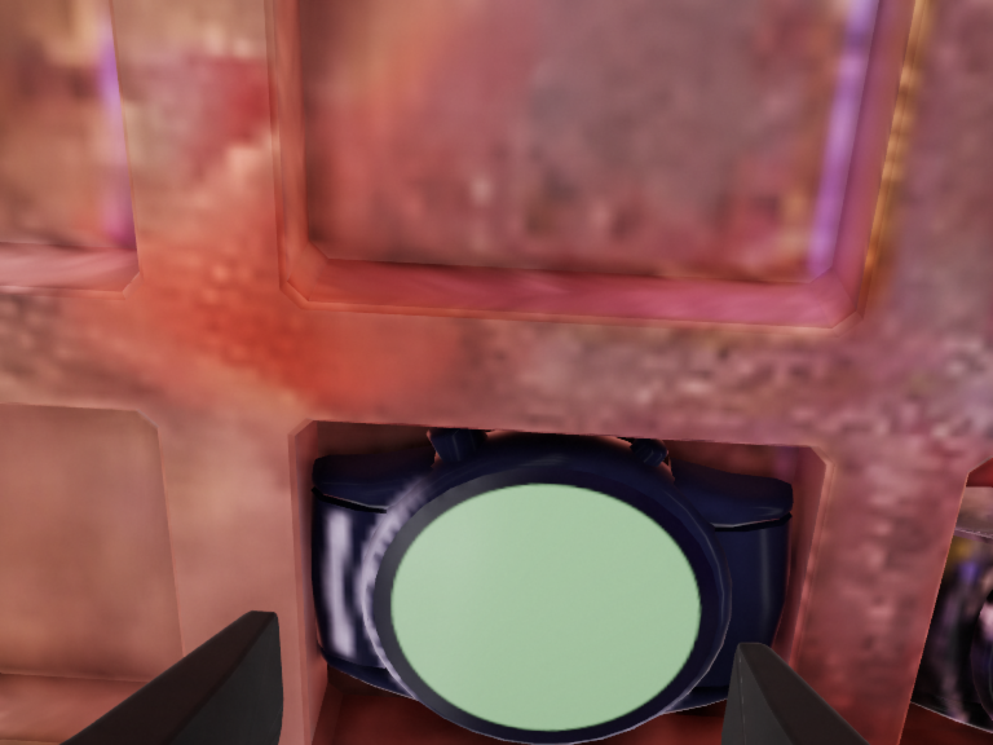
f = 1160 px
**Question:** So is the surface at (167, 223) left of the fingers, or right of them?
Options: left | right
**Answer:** left

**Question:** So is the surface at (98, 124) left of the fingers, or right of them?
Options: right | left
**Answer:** left

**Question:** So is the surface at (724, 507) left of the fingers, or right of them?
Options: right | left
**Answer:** right

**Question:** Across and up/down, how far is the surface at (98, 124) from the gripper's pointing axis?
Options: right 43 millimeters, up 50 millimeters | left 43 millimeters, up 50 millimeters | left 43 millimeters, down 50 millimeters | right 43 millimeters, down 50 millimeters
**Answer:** left 43 millimeters, up 50 millimeters

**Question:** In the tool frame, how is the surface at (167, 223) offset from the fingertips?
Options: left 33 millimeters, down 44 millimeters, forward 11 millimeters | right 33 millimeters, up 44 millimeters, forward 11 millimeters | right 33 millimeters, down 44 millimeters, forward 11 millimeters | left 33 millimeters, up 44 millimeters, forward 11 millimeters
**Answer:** left 33 millimeters, up 44 millimeters, forward 11 millimeters

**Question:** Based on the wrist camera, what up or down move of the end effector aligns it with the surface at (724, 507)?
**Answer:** Up 12 millimeters.

